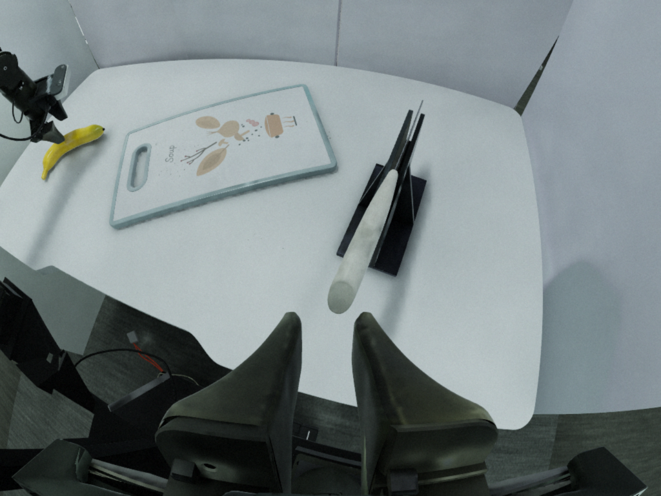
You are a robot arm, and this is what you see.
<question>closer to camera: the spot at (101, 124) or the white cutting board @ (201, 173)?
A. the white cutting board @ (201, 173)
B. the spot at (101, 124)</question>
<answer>A</answer>
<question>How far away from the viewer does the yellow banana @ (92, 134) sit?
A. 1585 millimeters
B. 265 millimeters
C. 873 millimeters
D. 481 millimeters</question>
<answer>D</answer>
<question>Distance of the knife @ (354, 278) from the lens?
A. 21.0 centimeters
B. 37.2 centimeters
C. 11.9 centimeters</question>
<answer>A</answer>
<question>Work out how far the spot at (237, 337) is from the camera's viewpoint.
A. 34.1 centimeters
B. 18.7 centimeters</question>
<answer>A</answer>
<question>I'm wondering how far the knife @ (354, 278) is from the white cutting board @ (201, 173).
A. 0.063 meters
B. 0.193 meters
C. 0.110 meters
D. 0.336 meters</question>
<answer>D</answer>
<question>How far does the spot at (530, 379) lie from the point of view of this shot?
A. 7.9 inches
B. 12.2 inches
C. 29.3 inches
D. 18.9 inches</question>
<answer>B</answer>
